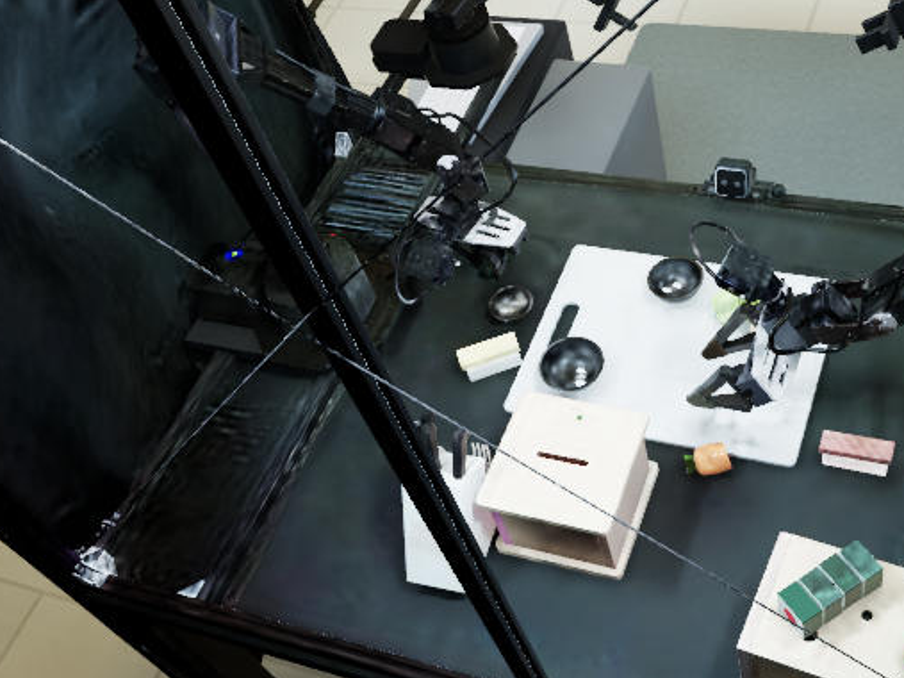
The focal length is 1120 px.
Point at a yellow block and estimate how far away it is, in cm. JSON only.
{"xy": [491, 354], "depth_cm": 139.3}
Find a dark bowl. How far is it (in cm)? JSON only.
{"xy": [558, 373], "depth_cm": 138.2}
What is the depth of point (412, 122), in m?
1.285
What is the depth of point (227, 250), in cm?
152.4
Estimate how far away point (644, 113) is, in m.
2.112
